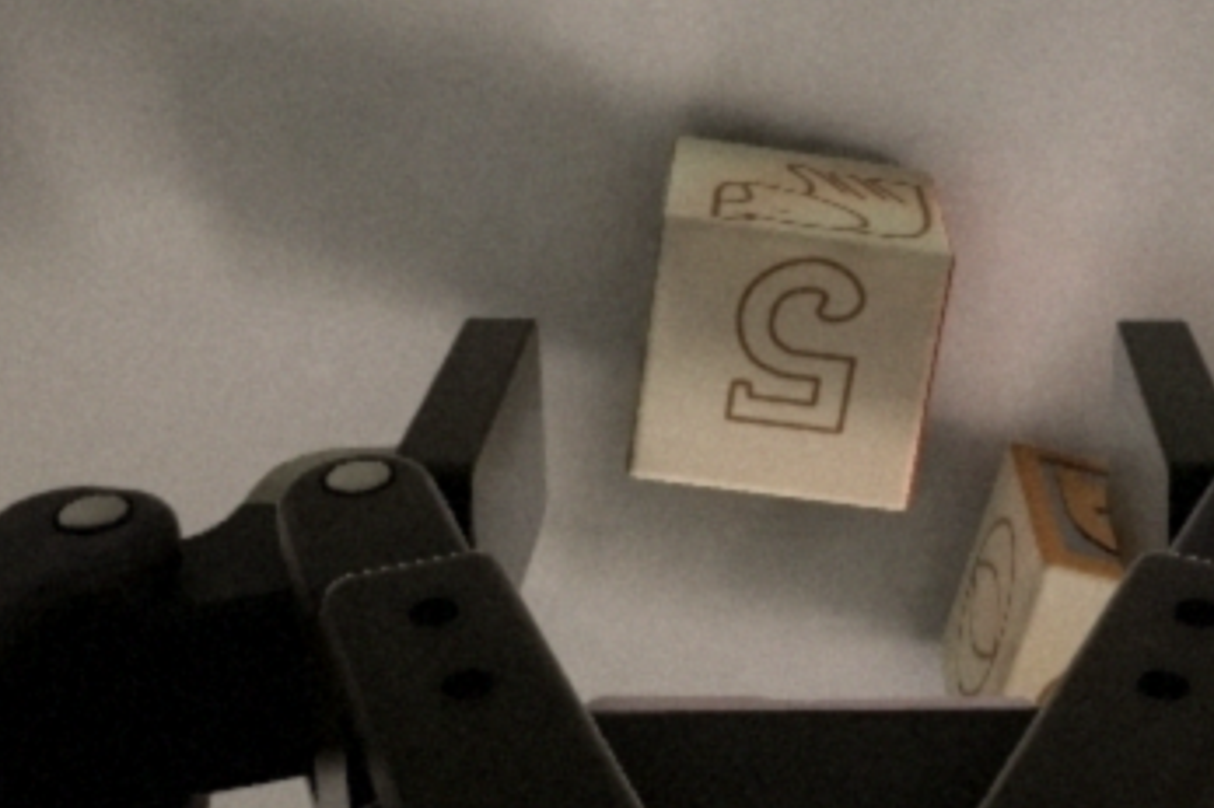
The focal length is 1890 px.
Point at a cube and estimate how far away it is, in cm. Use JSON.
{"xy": [757, 379], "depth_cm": 19.7}
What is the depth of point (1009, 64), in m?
0.220
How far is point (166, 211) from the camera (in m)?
0.221
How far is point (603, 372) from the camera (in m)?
0.230
